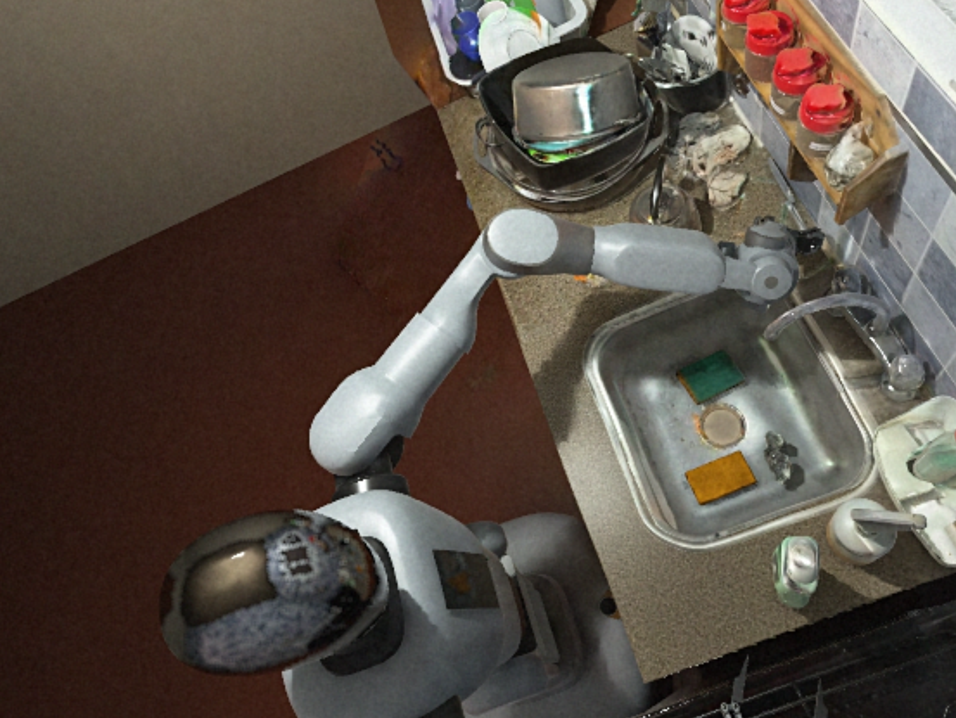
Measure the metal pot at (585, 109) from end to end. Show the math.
True span ≈ 23.7 cm
Edges: (513, 109), (635, 85)
Span in pixels = sqrt((635 - 513)^2 + (109 - 85)^2) = 124 px
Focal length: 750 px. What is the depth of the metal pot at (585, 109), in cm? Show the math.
Depth = focal length * true span / span in pixels = 750 * 23.7 / 124 = 143.3 cm
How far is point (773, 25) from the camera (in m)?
1.04
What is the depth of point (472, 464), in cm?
229.4
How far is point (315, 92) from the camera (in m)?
2.76
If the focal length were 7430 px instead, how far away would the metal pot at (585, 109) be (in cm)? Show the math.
Depth = focal length * true span / span in pixels = 7430 * 23.7 / 124 = 1420.1 cm
